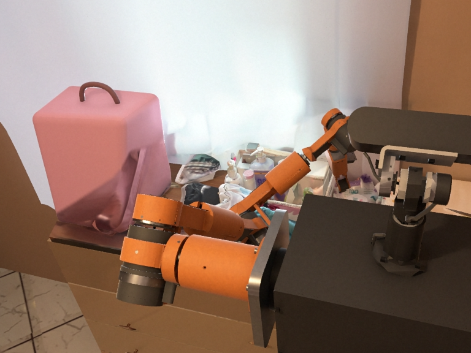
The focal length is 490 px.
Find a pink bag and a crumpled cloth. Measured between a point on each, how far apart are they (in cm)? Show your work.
Pink bag: pixel (92, 187), depth ≈ 150.3 cm
Crumpled cloth: pixel (195, 170), depth ≈ 167.3 cm
Offset in the image plane ≈ 30.5 cm
Depth offset = 167.3 - 150.3 = 17.0 cm
Total distance = sqrt(offset in the image plane^2 + depth offset^2) = sqrt(30.5^2 + 17.0^2) = 34.9 cm
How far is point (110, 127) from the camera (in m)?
1.39
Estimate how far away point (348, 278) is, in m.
0.59
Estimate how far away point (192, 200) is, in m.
1.53
